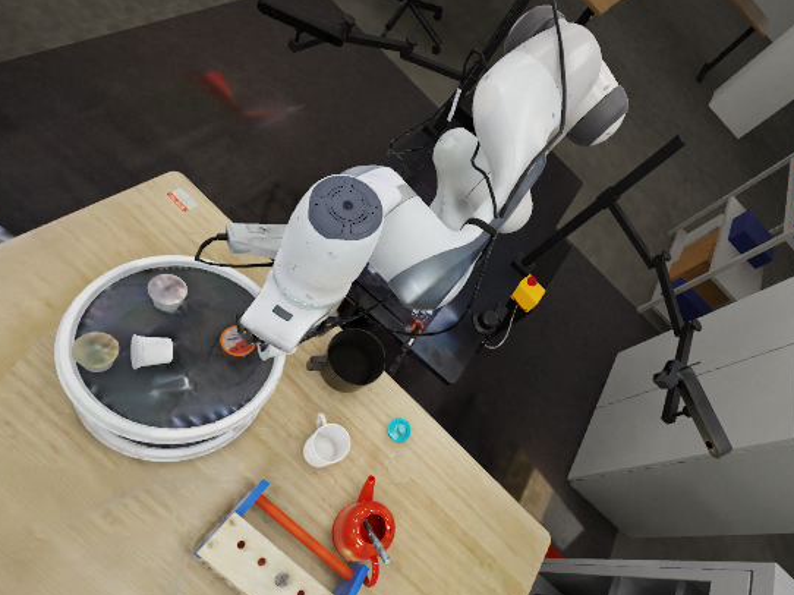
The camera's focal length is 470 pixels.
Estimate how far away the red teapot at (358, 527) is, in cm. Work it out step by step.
Physical span ≈ 12.0 cm
Opposite edges: (335, 518), (392, 540)
Span in pixels = sqrt((392 - 335)^2 + (540 - 518)^2) = 61 px
Depth = focal length * physical span / span in pixels = 470 * 12.0 / 61 = 92.5 cm
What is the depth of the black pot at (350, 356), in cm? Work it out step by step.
Physical span ≈ 14.2 cm
Opposite edges: (326, 383), (377, 338)
Span in pixels = sqrt((377 - 326)^2 + (383 - 338)^2) = 68 px
Depth = focal length * physical span / span in pixels = 470 * 14.2 / 68 = 98.1 cm
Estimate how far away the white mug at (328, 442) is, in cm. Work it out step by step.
Physical span ≈ 8.9 cm
Opposite edges: (318, 467), (336, 424)
Span in pixels = sqrt((336 - 318)^2 + (467 - 424)^2) = 47 px
Depth = focal length * physical span / span in pixels = 470 * 8.9 / 47 = 89.0 cm
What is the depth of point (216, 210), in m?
1.030
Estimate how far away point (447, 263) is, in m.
0.511
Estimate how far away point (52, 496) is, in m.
0.711
